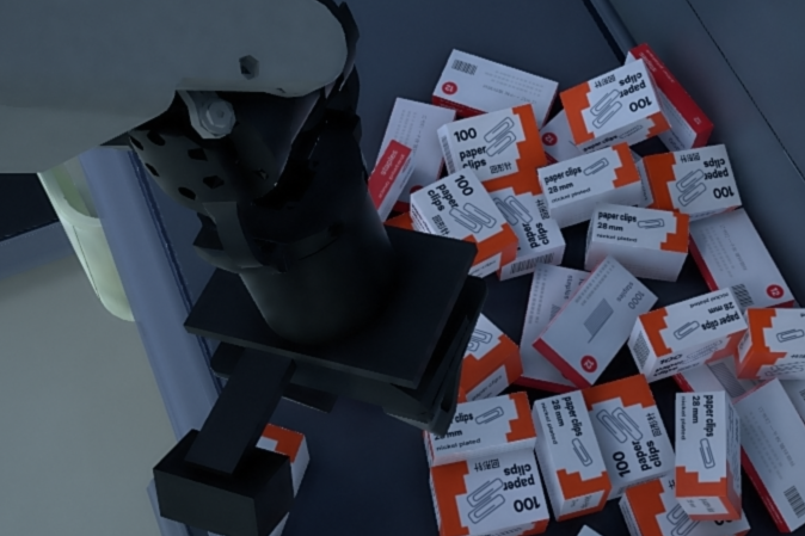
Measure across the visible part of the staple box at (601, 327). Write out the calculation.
Real span ≈ 3.6 cm
Edge pixels: (568, 300), (622, 344)
Span in pixels = √((622 − 568)² + (344 − 300)²) = 70 px
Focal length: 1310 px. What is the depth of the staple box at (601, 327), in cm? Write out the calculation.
Depth = focal length × real span / span in pixels = 1310 × 3.6 / 70 = 67.4 cm
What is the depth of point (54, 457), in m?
1.569
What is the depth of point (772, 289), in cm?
70.6
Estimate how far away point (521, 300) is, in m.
0.721
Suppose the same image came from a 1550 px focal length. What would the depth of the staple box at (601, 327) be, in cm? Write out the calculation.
Depth = focal length × real span / span in pixels = 1550 × 3.6 / 70 = 79.7 cm
